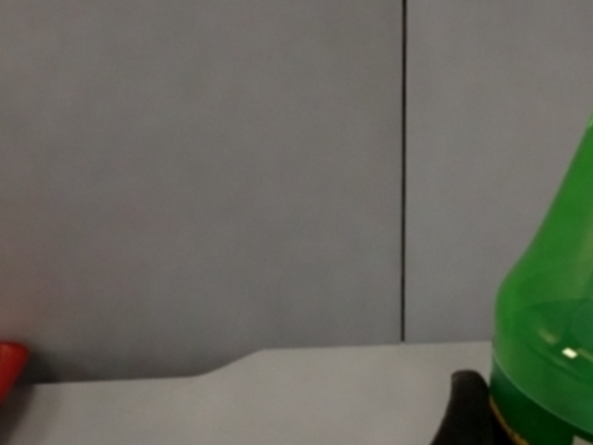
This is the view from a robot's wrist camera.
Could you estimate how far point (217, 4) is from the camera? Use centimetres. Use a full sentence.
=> Seen from the camera, point (217, 4) lies at a depth of 28.9 centimetres.
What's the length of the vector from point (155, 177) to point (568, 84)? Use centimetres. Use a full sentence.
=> Measured point to point, point (155, 177) and point (568, 84) are 26.1 centimetres apart.
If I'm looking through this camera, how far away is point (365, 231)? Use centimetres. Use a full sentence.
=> From the viewpoint of this photo, point (365, 231) is 32.6 centimetres away.
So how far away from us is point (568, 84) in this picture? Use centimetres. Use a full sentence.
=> The range from the camera to point (568, 84) is 27.3 centimetres.
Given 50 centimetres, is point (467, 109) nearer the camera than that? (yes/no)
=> yes
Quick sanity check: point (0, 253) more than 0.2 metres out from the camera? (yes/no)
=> yes
